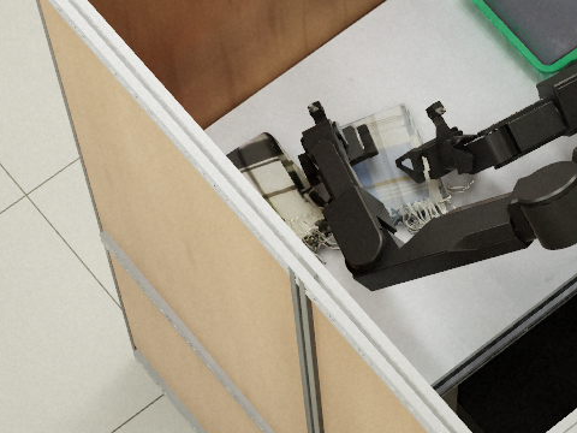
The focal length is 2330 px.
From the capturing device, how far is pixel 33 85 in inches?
217.80

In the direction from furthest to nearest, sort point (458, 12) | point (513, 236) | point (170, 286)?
point (458, 12), point (170, 286), point (513, 236)

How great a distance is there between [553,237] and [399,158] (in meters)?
0.590

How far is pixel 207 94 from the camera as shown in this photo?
450.2 centimetres

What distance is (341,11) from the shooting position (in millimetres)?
4623

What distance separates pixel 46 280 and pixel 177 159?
1685mm

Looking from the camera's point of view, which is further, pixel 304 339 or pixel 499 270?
pixel 499 270

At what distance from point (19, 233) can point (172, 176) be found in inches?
64.59

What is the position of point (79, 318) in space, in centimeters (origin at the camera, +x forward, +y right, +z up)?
(526.0, -47.1, -22.9)

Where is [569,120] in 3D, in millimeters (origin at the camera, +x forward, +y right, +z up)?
(4320, 522, 178)

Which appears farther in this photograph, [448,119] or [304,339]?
[448,119]

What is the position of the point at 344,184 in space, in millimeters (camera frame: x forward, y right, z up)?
(4228, 102, 58)

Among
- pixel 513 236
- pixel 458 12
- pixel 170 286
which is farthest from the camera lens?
pixel 458 12

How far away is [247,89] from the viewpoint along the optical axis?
4.599m

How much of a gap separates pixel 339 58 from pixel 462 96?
260 millimetres

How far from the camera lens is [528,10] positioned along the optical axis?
4.632 m

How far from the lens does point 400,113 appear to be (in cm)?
455.3

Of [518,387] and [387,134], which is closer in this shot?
[387,134]

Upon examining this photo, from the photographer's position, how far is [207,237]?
3840 mm

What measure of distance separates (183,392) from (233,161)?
2.218 feet

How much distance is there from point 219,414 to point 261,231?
1341 mm

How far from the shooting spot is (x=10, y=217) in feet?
17.655

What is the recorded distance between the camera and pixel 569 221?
154.32 inches
